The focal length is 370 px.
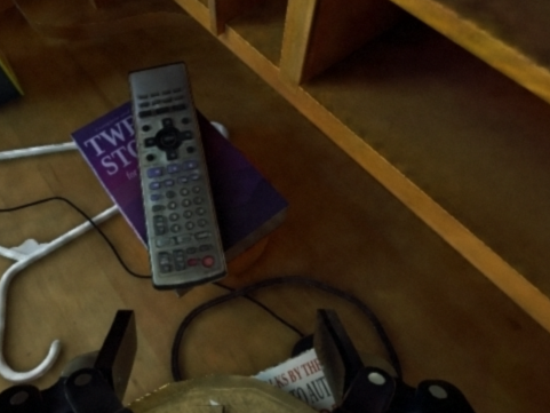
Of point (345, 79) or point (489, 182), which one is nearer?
point (489, 182)

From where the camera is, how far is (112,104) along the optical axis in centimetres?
41.9

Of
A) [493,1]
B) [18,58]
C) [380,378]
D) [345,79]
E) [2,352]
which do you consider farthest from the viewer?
[18,58]

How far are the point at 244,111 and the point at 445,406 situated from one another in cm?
36.4

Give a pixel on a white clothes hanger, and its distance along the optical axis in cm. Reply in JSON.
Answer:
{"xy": [36, 251], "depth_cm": 32.4}

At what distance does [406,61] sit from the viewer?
251 millimetres

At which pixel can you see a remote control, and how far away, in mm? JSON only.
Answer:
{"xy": [160, 159], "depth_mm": 277}

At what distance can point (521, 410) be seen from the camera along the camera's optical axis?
316 millimetres

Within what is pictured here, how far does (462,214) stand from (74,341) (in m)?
0.304

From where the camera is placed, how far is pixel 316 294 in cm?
34.0

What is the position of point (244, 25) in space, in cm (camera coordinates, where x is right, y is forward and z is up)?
(-2.3, 25.7, 12.1)

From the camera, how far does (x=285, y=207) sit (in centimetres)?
28.7

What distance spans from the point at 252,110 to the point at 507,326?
317 mm

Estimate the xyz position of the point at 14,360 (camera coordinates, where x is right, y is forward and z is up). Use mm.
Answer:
(-224, 285, -133)

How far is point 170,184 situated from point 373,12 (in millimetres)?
168

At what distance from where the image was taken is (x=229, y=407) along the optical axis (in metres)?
0.261

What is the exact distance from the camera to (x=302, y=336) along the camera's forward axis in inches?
12.47

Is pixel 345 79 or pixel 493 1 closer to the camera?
pixel 493 1

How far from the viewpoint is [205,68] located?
456mm
